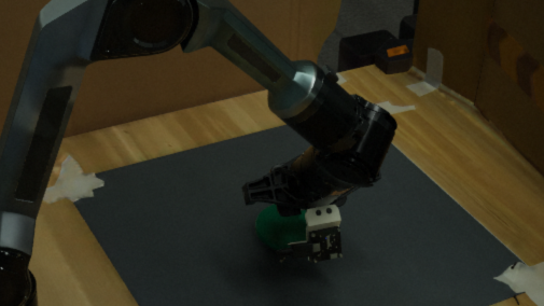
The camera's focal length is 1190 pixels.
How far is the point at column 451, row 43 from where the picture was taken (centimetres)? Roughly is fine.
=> The point at column 451, row 43 appears at a camera distance of 156 cm.
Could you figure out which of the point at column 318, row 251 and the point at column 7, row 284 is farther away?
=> Checking the point at column 318, row 251 against the point at column 7, row 284, the farther from the camera turns out to be the point at column 318, row 251.
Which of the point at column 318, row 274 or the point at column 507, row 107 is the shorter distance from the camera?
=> The point at column 318, row 274 and the point at column 507, row 107 differ in depth, and the closer of them is the point at column 318, row 274.
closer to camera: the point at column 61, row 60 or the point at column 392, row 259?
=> Looking at the point at column 61, row 60 and the point at column 392, row 259, the camera sits closer to the point at column 61, row 60.
